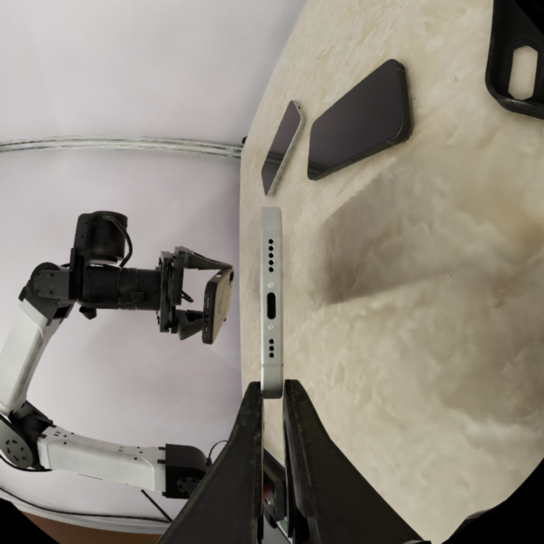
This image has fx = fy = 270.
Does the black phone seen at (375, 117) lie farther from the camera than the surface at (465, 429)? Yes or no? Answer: Yes.
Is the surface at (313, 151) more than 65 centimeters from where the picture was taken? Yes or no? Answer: No.
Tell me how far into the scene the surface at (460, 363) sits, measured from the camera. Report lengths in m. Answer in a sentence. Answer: The surface at (460, 363) lies at roughly 0.108 meters from the camera.
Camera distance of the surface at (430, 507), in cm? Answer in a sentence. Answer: The camera is separated from the surface at (430, 507) by 9.7 centimeters.
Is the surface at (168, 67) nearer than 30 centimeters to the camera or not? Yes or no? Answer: No.
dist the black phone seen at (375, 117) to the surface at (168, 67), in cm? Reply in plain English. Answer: Straight-line distance, the black phone seen at (375, 117) to the surface at (168, 67): 55.2 centimeters.
